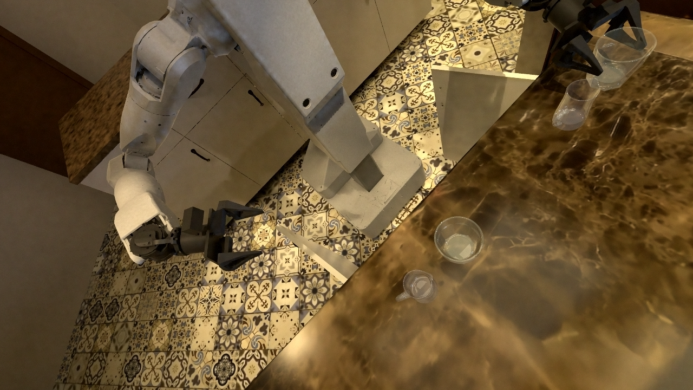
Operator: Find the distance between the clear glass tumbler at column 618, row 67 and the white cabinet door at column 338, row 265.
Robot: ~34.6in
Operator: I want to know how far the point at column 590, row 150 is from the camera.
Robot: ~20.9in
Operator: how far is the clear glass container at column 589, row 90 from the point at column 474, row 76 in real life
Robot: ~20.4in
